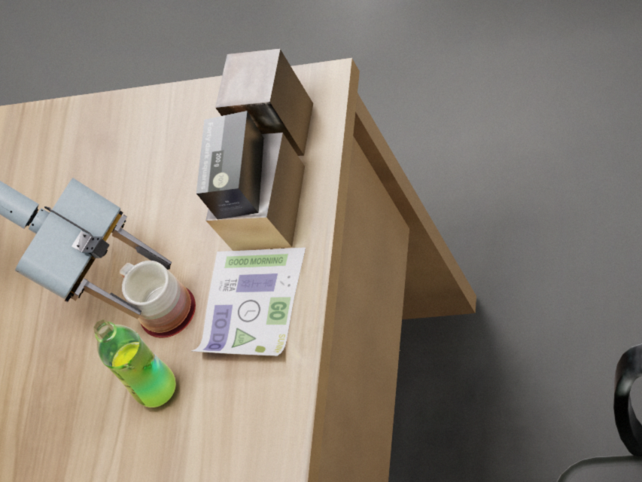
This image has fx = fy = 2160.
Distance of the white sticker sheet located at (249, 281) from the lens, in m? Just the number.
3.15
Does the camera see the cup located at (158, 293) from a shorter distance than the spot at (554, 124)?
yes
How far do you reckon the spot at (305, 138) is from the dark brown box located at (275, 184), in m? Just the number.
0.16
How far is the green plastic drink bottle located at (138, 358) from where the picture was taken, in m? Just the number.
2.99
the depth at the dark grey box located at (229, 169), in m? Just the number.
3.05
